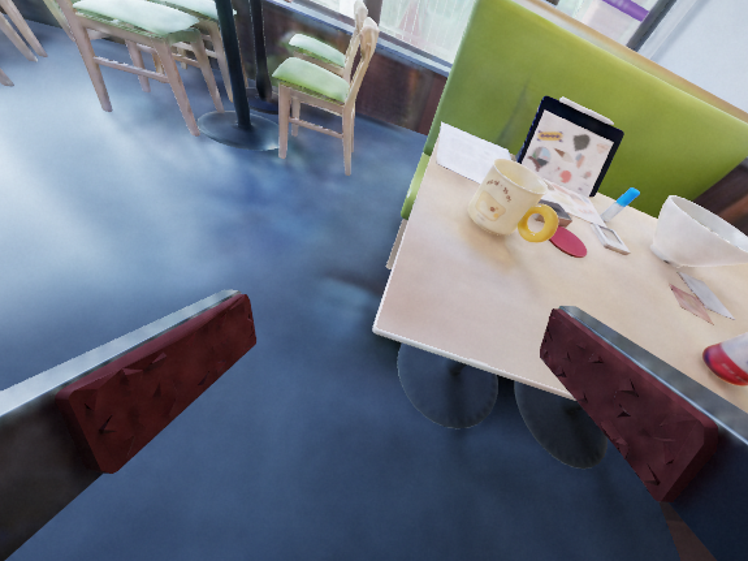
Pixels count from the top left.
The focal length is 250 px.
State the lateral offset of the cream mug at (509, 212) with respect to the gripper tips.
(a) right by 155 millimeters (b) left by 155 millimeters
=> a
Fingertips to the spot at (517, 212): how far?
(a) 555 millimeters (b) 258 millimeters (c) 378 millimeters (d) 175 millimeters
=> c
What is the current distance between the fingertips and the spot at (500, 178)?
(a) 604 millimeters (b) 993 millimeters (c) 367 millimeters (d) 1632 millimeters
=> c
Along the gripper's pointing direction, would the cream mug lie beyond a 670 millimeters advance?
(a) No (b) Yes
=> a
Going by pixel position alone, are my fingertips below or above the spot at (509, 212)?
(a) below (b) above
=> a
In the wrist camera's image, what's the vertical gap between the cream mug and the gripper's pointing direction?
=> up by 17 millimeters
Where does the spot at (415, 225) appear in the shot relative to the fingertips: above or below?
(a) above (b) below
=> a
